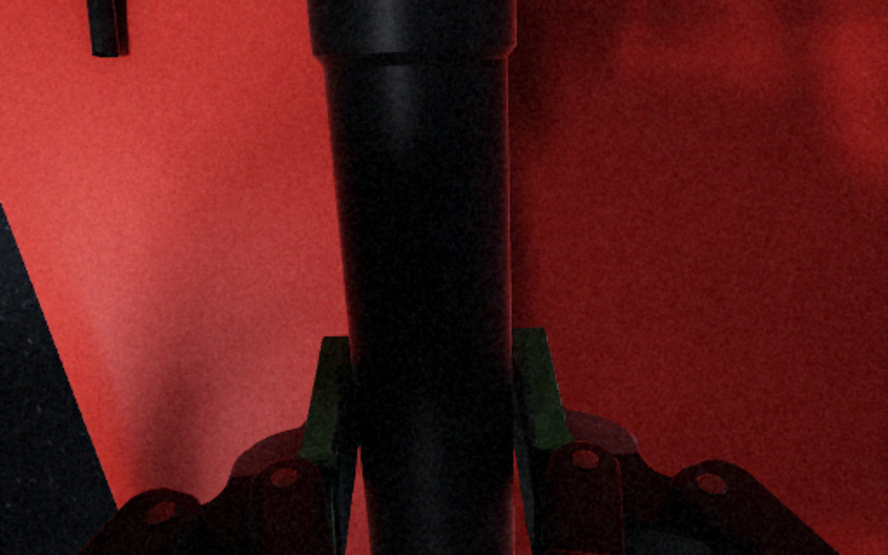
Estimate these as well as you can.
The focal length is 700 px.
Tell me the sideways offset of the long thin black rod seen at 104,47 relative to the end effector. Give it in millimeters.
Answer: 92 mm left
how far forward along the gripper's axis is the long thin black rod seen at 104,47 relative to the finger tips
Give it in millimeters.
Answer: 81 mm
